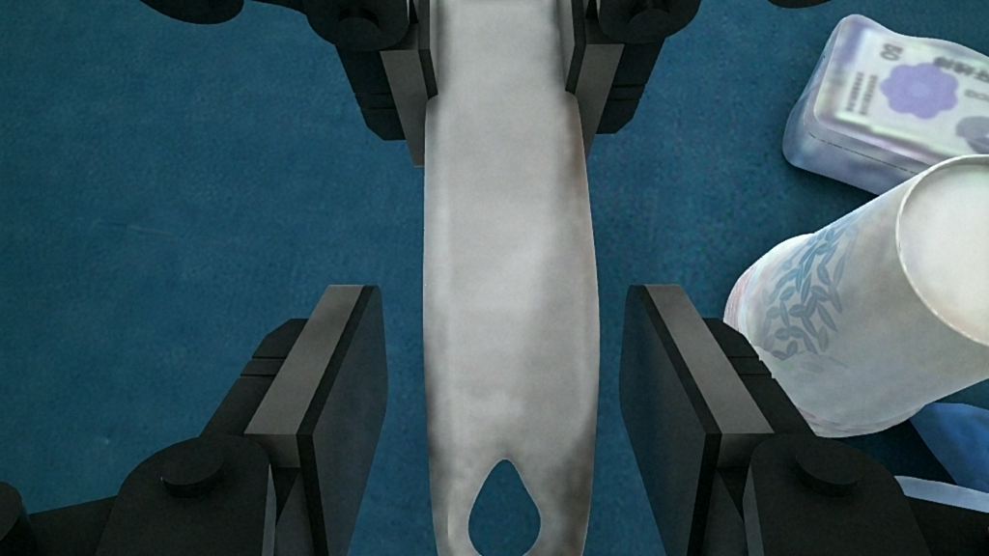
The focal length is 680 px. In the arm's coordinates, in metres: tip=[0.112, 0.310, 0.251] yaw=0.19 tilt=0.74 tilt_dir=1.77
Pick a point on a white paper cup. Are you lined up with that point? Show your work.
White paper cup: pixel (881, 382)
Spot straight below the gripper: (499, 441)
Gap right in the picture ~ 0.110 m
Gap up in the picture ~ 0.011 m
Picture right, in the arm's axes = (cos(yaw), sin(yaw)) = (cos(0.19), sin(0.19)) = (0.982, 0.189)
Picture up, in the arm's axes = (-sin(yaw), cos(yaw)) = (-0.189, 0.982)
Move = gap right * picture right + gap up * picture up = 0.110 * (0.982, 0.189) + 0.011 * (-0.189, 0.982) = (0.106, 0.032) m
Target = tip + move = (0.112, 0.310) + (0.106, 0.032) = (0.218, 0.342) m
Distance to move = sqrt(0.106**2 + 0.032**2) = 0.111 m
Lined up (within 0.02 m)? 0.111 >= 0.02, so no
